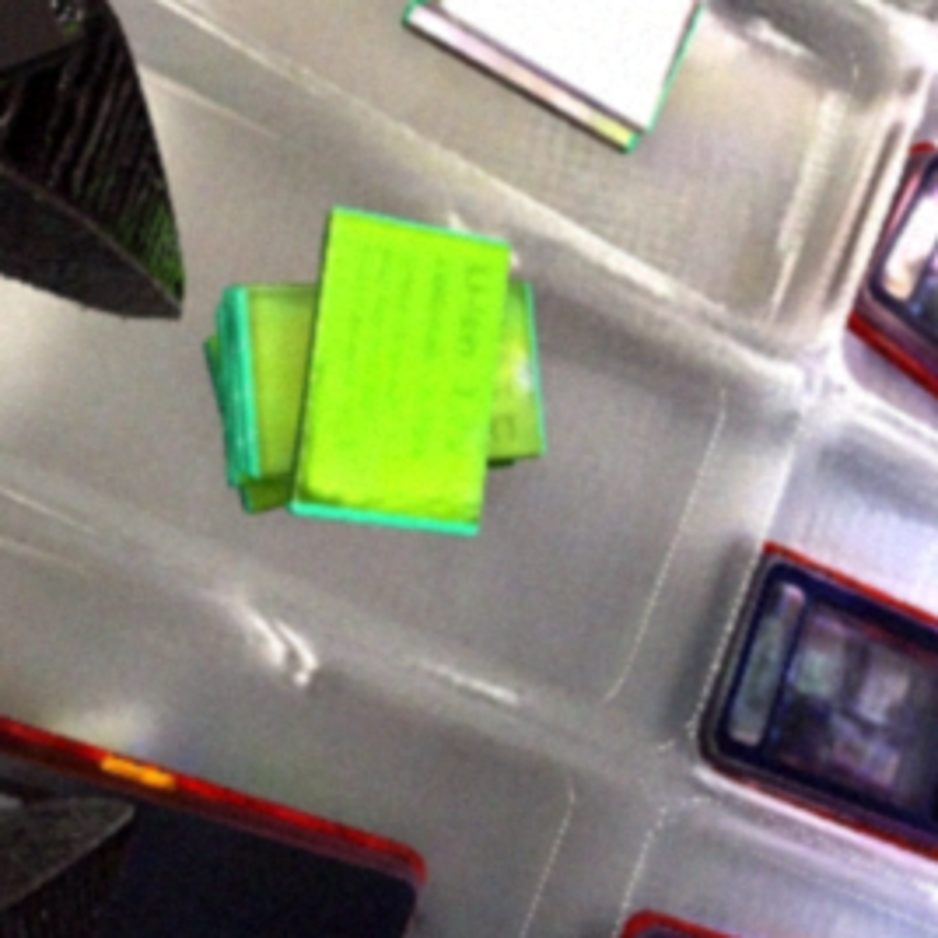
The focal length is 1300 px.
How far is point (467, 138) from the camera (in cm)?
27.7
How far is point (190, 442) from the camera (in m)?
0.249
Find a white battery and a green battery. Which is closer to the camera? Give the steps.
White battery: at (621, 40), depth ≈ 28.1 cm
Green battery: at (435, 302), depth ≈ 24.1 cm
Depths: 24.1 < 28.1
Answer: green battery
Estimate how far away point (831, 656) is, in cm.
28.9
